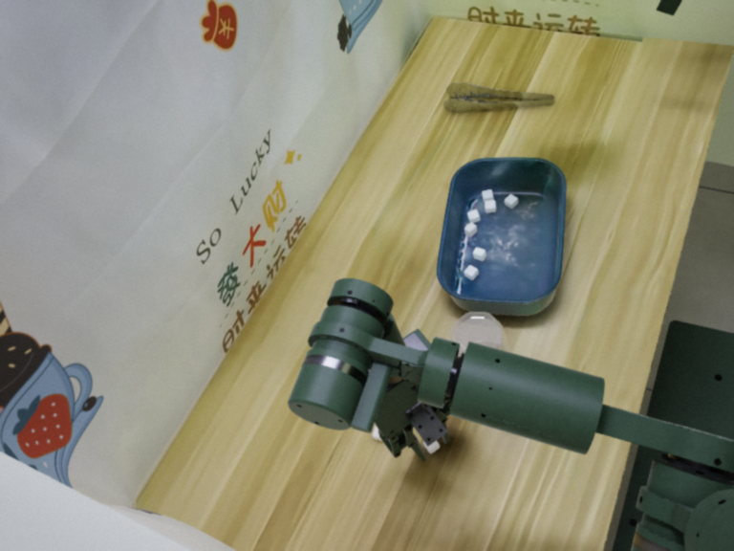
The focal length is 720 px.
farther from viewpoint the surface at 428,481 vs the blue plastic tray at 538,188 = The blue plastic tray at 538,188
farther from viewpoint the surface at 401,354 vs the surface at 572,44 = The surface at 572,44
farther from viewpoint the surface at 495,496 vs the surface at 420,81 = The surface at 420,81
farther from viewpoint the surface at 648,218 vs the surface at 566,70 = The surface at 566,70
